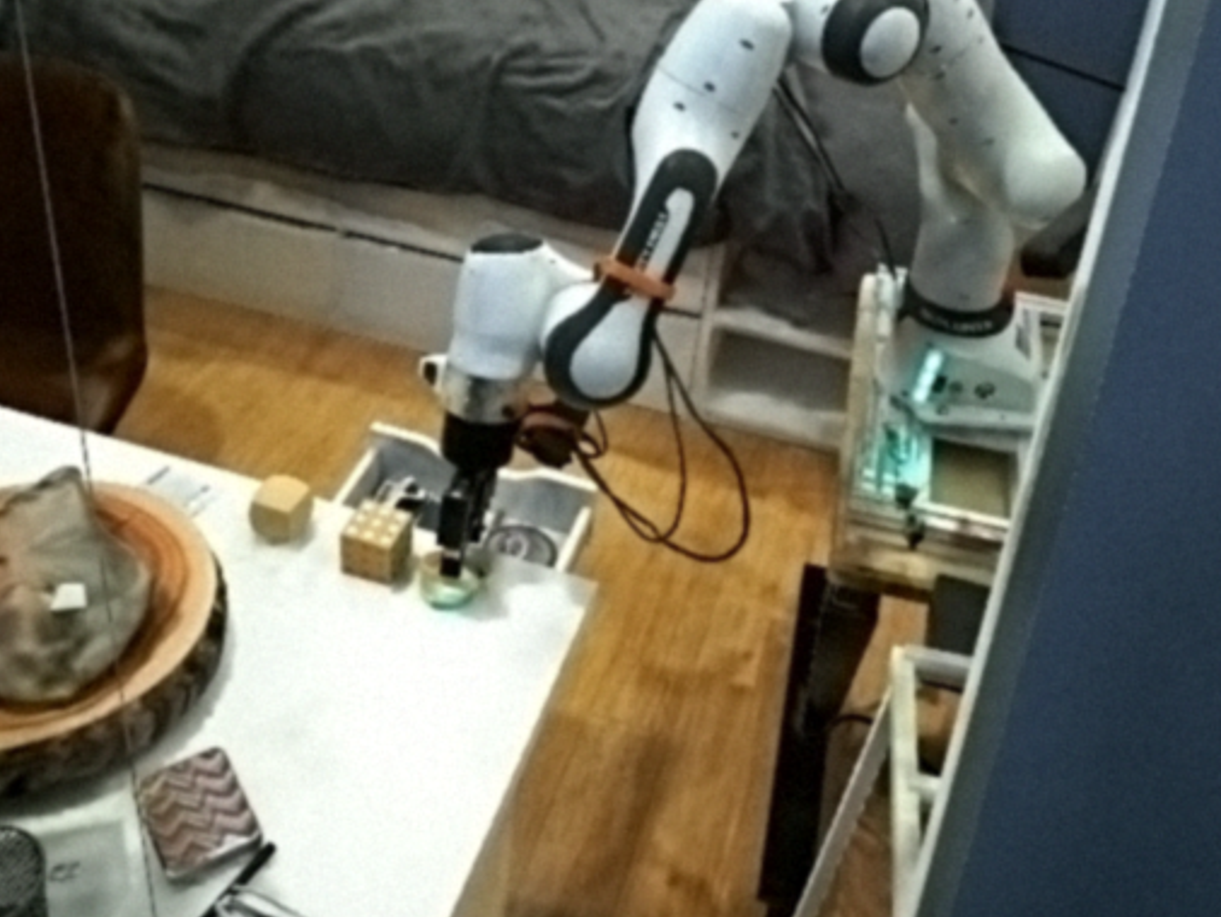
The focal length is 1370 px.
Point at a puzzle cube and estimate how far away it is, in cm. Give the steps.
Location: (382, 553)
Edge pixels: (364, 579), (386, 506)
Span in the image = √((386 − 364)² + (579 − 506)²) = 76 px
Physical span ≈ 7.6 cm
Depth = focal length × physical span ÷ span in the image = 1370 × 7.6 ÷ 76 = 137.0 cm
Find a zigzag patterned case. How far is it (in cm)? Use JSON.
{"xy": [191, 804], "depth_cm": 116.9}
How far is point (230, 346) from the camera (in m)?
2.914
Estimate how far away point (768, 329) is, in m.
2.697
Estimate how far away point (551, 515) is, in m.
1.849
